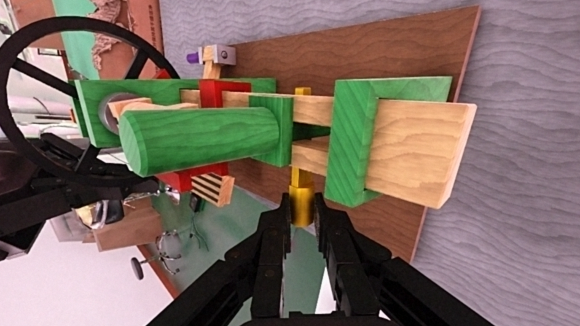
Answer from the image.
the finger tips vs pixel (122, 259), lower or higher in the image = Higher.
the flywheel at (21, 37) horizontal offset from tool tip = 0.159 m to the left.
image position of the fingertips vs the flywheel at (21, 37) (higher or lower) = Lower.
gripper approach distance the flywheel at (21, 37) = 0.016 m.
